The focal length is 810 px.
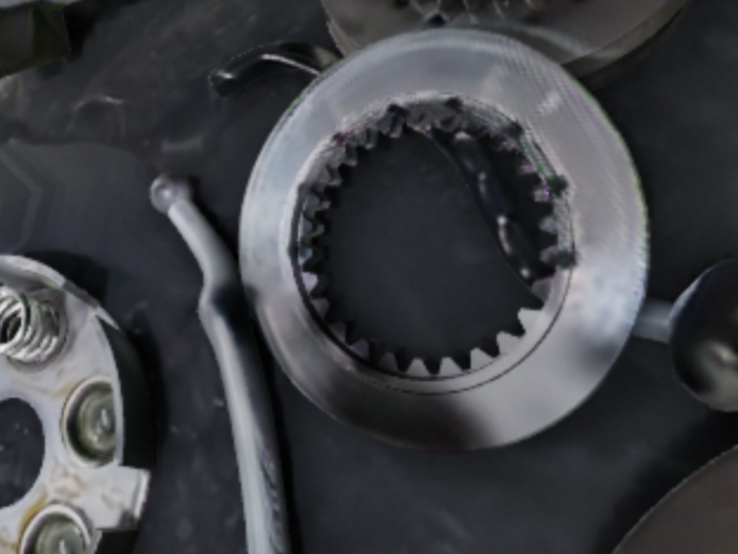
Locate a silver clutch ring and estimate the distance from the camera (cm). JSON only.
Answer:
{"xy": [583, 306], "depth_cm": 18.6}

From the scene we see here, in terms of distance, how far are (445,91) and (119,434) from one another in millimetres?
117

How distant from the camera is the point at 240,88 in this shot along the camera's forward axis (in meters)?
0.25

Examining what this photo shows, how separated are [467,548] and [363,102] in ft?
0.34

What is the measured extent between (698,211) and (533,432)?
0.06m

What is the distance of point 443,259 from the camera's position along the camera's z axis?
216 millimetres

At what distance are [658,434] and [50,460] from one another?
0.503ft

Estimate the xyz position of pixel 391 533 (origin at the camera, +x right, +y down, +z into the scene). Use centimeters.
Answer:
(0.2, 5.7, 20.5)

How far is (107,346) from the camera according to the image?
0.21 m

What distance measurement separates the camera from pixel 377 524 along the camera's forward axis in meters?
0.21

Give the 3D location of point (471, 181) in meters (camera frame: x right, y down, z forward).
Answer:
(0.023, -0.025, 0.211)

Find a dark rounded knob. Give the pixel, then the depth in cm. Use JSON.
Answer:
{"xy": [713, 337], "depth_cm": 18.3}

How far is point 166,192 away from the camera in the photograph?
0.754ft

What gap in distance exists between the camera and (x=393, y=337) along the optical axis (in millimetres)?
215

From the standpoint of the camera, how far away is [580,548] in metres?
0.19

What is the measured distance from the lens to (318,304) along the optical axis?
212 mm
